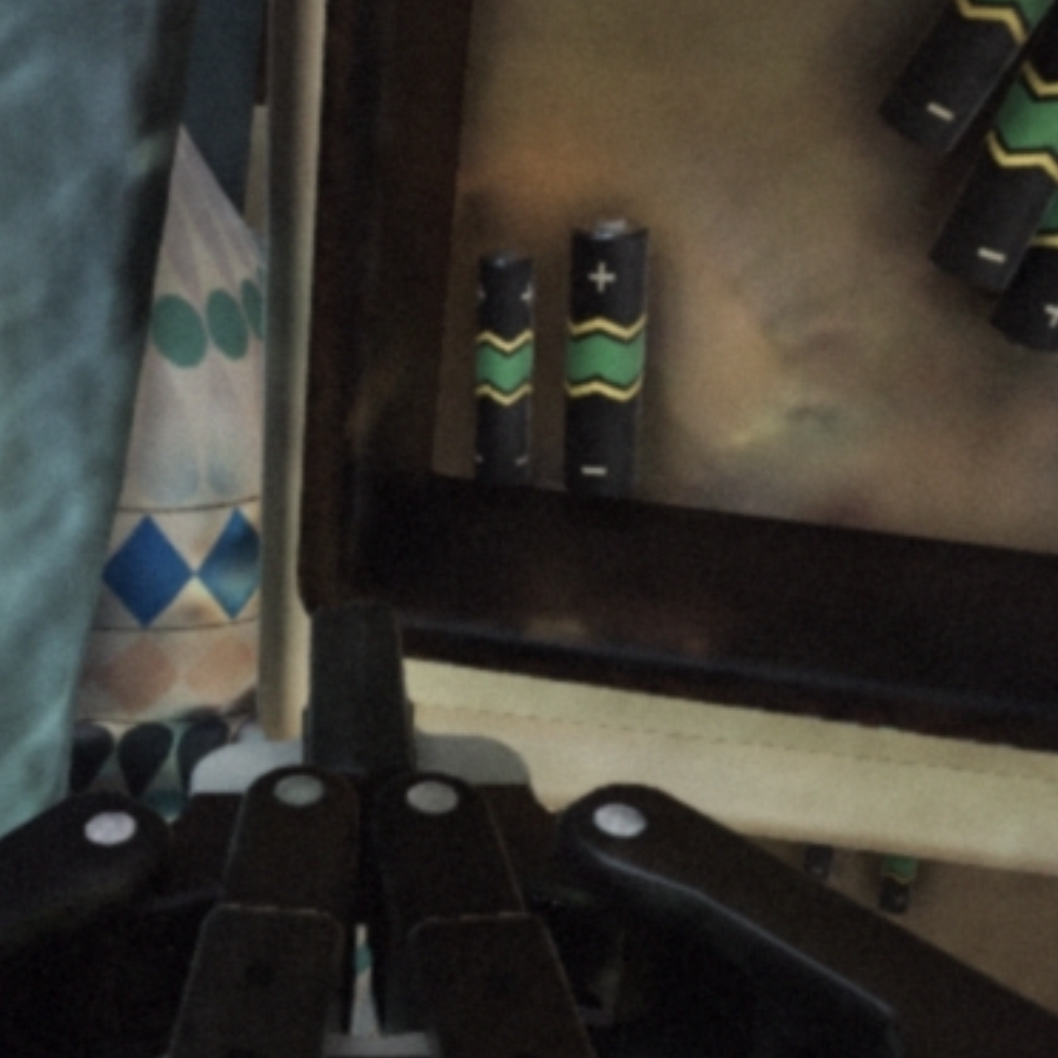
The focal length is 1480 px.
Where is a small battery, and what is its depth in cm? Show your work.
Pixel: (500, 466)
Endpoints: (499, 487), (507, 245)
Size in pixels = sqrt((507 - 499)**2 + (487 - 245)**2) = 242 px
Real size ~ 4.4 cm
Depth = focal length * real size / size in pixels = 1480 * 4.4 / 242 = 26.9 cm
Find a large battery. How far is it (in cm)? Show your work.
Pixel: (594, 409)
Endpoints: (596, 498), (611, 214)
Size in pixels = sqrt((611 - 596)**2 + (498 - 214)**2) = 284 px
Real size ~ 5.0 cm
Depth = focal length * real size / size in pixels = 1480 * 5.0 / 284 = 26.1 cm
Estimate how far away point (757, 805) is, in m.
0.324
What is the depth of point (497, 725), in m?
0.329
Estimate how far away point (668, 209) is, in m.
0.251
